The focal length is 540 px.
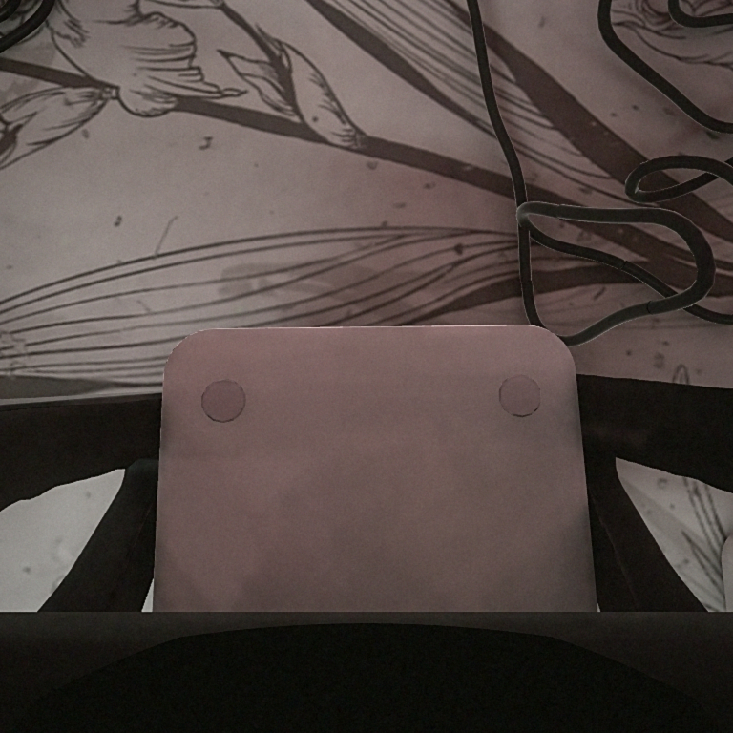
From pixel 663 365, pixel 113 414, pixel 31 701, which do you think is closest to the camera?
pixel 31 701

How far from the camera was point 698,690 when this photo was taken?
1.4 centimetres

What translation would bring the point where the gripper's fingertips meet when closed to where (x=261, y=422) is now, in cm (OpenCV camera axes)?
(-1.7, -0.2, -1.7)

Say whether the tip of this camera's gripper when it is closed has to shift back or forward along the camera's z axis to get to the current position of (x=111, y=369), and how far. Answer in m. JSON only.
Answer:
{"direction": "forward", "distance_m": 0.033}

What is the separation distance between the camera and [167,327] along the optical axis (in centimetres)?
13.6

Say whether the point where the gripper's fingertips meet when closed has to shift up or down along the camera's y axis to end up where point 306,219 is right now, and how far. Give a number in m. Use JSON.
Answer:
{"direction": "up", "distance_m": 0.049}

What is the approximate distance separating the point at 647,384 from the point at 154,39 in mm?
152

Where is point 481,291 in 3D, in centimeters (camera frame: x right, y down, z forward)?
(2.9, -1.9, 13.7)

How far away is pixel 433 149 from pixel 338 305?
1.93 inches

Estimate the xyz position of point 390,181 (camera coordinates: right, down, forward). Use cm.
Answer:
(0.6, -4.8, 14.1)

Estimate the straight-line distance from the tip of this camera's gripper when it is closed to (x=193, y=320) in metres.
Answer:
0.061

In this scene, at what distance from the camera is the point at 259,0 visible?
0.148 metres

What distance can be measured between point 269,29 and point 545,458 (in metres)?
0.135

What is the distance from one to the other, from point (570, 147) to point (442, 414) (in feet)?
0.315

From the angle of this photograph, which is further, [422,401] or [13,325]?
[13,325]

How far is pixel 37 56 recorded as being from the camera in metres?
0.146

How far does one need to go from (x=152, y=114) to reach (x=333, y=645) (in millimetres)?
157

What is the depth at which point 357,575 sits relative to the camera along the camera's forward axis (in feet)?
0.265

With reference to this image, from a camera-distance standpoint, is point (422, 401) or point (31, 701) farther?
point (422, 401)

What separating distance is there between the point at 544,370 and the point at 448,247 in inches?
2.38

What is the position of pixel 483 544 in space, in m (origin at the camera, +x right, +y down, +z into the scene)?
(0.018, 0.027, 0.082)

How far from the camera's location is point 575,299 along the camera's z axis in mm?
137

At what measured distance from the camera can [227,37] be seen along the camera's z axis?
0.147 meters

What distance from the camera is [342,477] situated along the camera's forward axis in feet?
0.273

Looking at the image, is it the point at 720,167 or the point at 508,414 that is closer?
the point at 508,414

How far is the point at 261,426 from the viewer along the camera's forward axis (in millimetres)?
84

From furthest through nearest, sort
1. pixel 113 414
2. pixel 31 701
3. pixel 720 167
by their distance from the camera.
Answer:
pixel 720 167 > pixel 113 414 > pixel 31 701
